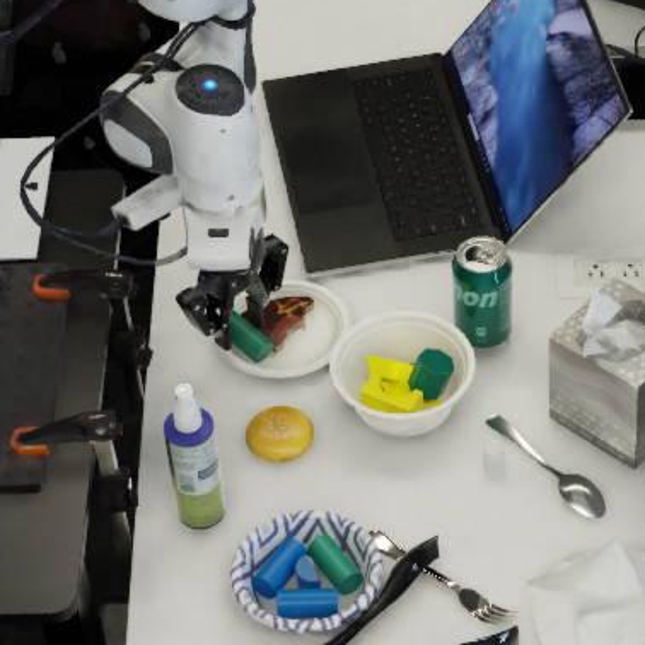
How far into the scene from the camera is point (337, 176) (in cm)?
269.2

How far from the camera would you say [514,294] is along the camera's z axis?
8.400 feet

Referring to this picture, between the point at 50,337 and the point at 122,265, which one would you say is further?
the point at 122,265

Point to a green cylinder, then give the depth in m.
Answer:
(241, 326), 2.497 m

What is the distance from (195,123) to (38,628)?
1.192 m

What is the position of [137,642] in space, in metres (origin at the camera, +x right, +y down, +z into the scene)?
(-0.183, 0.316, 2.262)

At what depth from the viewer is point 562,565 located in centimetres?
227.3

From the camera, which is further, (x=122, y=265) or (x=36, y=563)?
(x=122, y=265)

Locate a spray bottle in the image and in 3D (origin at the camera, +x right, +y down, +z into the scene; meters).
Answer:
[202, 454], at (-0.120, 0.131, 2.272)

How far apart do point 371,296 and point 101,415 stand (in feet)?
1.522

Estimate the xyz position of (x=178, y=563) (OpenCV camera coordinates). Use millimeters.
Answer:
(-147, 246, 2327)

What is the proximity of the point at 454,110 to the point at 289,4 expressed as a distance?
12.35 inches

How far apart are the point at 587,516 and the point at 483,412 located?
0.584 feet

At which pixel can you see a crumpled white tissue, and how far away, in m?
(589, 613), 2.231 m

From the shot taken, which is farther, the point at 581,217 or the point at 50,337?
the point at 581,217

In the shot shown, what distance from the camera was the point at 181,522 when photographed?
2.363m

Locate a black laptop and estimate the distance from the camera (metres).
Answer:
(354,171), 2.696 metres

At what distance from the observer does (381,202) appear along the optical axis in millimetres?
2657

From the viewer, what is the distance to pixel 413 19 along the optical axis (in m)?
2.905

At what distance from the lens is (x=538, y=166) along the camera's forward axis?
2.601m

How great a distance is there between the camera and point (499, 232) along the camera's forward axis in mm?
2610
